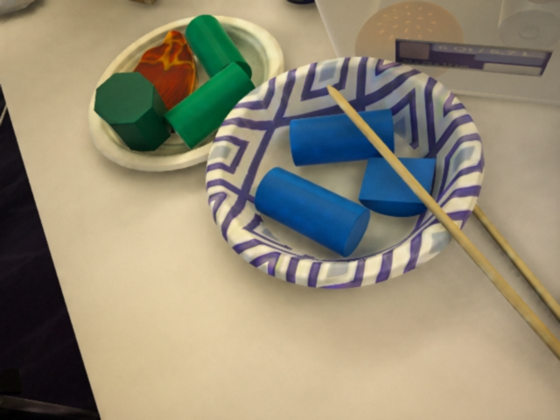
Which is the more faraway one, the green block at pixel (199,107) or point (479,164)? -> It's the green block at pixel (199,107).
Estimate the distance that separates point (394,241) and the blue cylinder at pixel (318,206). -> I get 4.7cm.
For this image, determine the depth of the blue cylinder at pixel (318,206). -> 23.2cm.
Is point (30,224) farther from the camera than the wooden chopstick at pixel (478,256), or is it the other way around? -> Point (30,224), by depth.
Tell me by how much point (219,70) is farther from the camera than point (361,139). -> Approximately 5.1cm.
